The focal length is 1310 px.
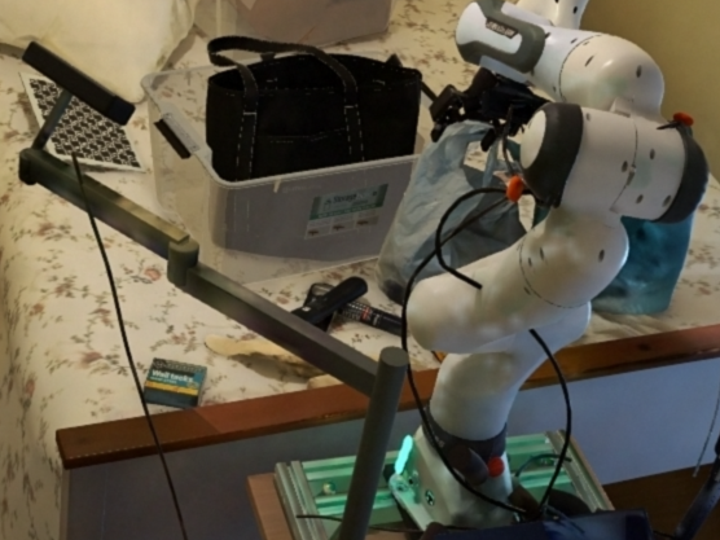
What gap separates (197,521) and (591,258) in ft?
2.864

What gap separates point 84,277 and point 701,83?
5.933 feet

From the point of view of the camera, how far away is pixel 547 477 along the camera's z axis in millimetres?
2035

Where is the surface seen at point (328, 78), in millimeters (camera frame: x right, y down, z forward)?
(-62, -374, 2549)

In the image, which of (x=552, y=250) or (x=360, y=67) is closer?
(x=552, y=250)

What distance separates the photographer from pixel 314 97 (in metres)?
2.446

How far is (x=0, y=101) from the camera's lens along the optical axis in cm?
274.3

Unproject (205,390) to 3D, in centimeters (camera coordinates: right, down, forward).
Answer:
(-25.2, 19.6, 213.8)

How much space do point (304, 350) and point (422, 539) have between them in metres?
0.470

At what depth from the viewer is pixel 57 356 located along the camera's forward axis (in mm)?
2178

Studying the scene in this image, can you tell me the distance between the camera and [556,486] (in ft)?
6.608

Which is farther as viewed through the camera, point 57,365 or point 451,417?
point 57,365

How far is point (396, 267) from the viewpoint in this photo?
236.9cm

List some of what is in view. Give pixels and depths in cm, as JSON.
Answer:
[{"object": "black remote control", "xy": [324, 304], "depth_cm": 231.3}, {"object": "small box", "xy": [166, 378], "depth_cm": 211.0}, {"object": "white pillow", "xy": [121, 11], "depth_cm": 282.4}]

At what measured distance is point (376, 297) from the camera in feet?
7.977

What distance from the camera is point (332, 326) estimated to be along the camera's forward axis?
2.343m

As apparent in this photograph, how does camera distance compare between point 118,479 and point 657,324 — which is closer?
point 118,479

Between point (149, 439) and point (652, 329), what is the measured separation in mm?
1011
